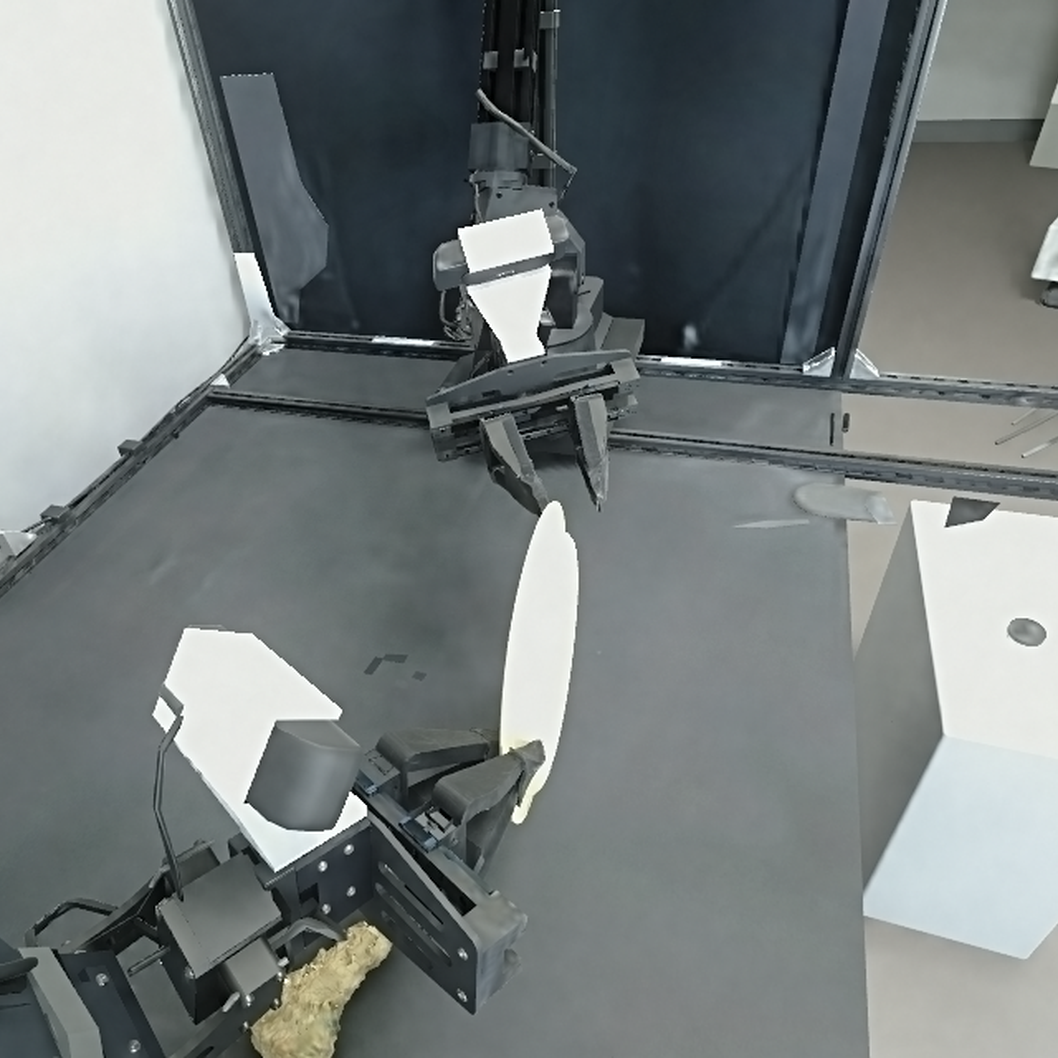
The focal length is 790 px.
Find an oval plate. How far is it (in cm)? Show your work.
Location: (557, 589)
Endpoints: (518, 822), (558, 502)
Span in the image = sqrt((558 - 518)^2 + (822 - 502)^2) = 322 px
True span ≈ 17.9 cm
Depth = focal length * true span / span in the image = 790 * 17.9 / 322 = 43.9 cm
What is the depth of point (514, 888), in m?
0.481
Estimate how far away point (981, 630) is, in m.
0.989
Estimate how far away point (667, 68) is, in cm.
86.2
